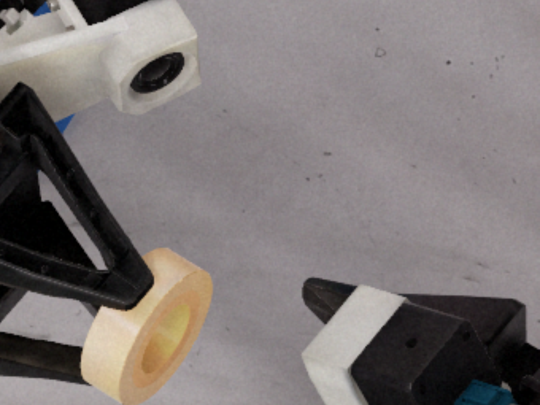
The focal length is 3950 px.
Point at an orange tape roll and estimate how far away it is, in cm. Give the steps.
Position in the image: (151, 343)
Edge pixels: (104, 393), (187, 260)
Size in the image = √((187 − 104)² + (393 − 260)²) = 157 px
Actual size ≈ 5.1 cm
Depth = focal length × actual size ÷ size in the image = 3950 × 5.1 ÷ 157 = 128.3 cm
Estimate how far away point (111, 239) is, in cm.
127.8
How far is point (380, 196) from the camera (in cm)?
161.0
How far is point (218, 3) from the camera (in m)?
1.648
